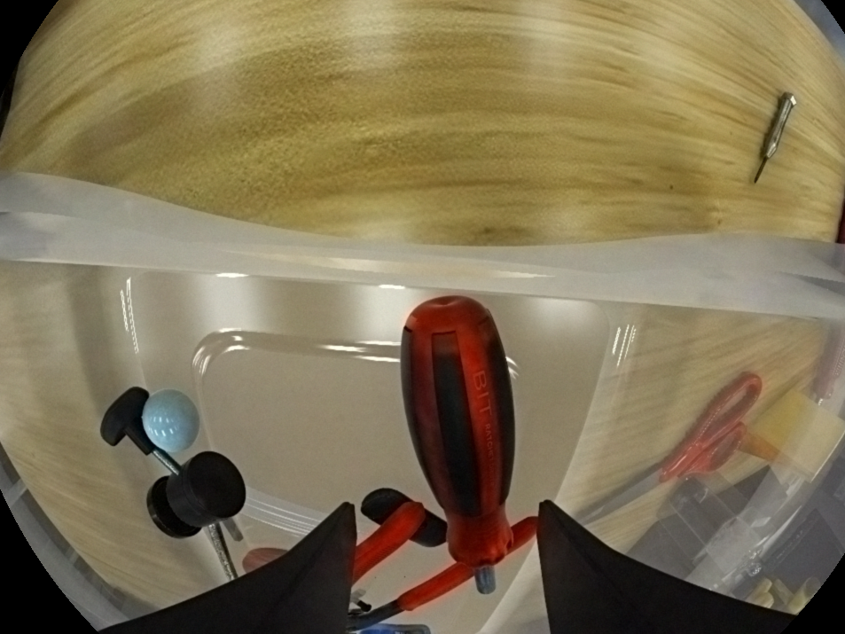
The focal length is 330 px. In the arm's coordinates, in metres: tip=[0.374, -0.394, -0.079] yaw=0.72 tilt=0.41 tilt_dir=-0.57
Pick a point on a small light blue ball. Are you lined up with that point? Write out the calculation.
Small light blue ball: at (181, 420)
Going straight down, the gripper lands at: (439, 481)
Gap right in the picture ≈ -0.089 m
Gap up in the picture ≈ 0.013 m
Picture right, in the arm's axes = (cos(yaw), sin(yaw)) = (cos(0.72), sin(0.72)) = (0.752, 0.659)
Picture up, in the arm's axes = (-sin(yaw), cos(yaw)) = (-0.659, 0.752)
Move = gap right × picture right + gap up × picture up = -0.089 × (0.752, 0.659) + 0.013 × (-0.659, 0.752) = (-0.075, -0.049) m
Target = tip + move = (0.374, -0.394) + (-0.075, -0.049) = (0.299, -0.443) m
Distance to move = √((-0.075)² + (-0.049)²) = 0.090 m
Lined up (within 0.02 m)? 0.090 ≥ 0.02, so no
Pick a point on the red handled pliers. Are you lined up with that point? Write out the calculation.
Red handled pliers: at (411, 511)
Going straight down, the gripper lands at: (439, 481)
Gap right in the picture ≈ -0.009 m
Gap up in the picture ≈ -0.029 m
Picture right, in the arm's axes = (cos(yaw), sin(yaw)) = (cos(0.72), sin(0.72)) = (0.752, 0.659)
Picture up, in the arm's axes = (-sin(yaw), cos(yaw)) = (-0.659, 0.752)
Move = gap right × picture right + gap up × picture up = -0.009 × (0.752, 0.659) + (-0.029) × (-0.659, 0.752) = (0.012, -0.028) m
Target = tip + move = (0.374, -0.394) + (0.012, -0.028) = (0.386, -0.422) m
Distance to move = √(0.012² + (-0.028)²) = 0.030 m
Lined up (within 0.02 m)? 0.030 ≥ 0.02, so no
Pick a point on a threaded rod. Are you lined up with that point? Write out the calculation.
Threaded rod: at (213, 530)
Going straight down, the gripper lands at: (439, 481)
Gap right in the picture ≈ -0.114 m
Gap up in the picture ≈ -0.068 m
Picture right, in the arm's axes = (cos(yaw), sin(yaw)) = (cos(0.72), sin(0.72)) = (0.752, 0.659)
Picture up, in the arm's axes = (-sin(yaw), cos(yaw)) = (-0.659, 0.752)
Move = gap right × picture right + gap up × picture up = -0.114 × (0.752, 0.659) + (-0.068) × (-0.659, 0.752) = (-0.041, -0.126) m
Target = tip + move = (0.374, -0.394) + (-0.041, -0.126) = (0.333, -0.520) m
Distance to move = √((-0.041)² + (-0.126)²) = 0.133 m
Lined up (within 0.02 m)? 0.133 ≥ 0.02, so no
